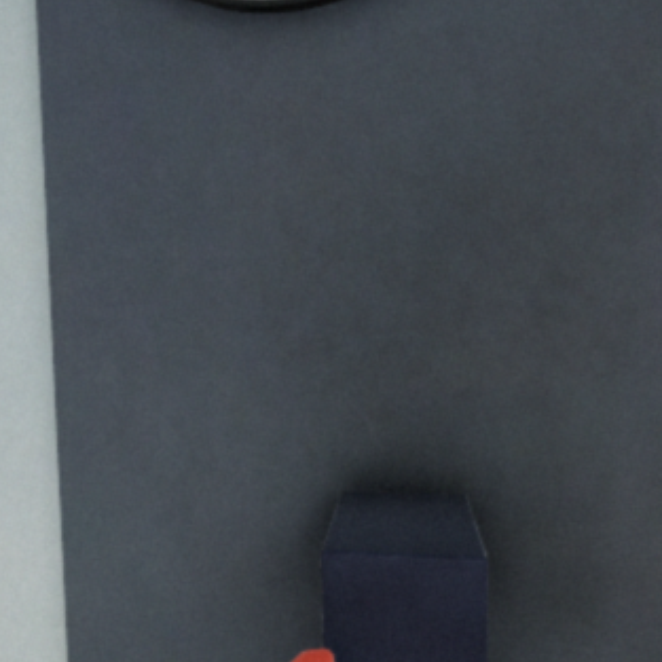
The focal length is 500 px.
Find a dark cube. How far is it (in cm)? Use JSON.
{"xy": [383, 629], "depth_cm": 8.9}
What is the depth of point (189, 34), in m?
0.117
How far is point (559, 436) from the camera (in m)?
0.112
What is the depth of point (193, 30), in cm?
11.7
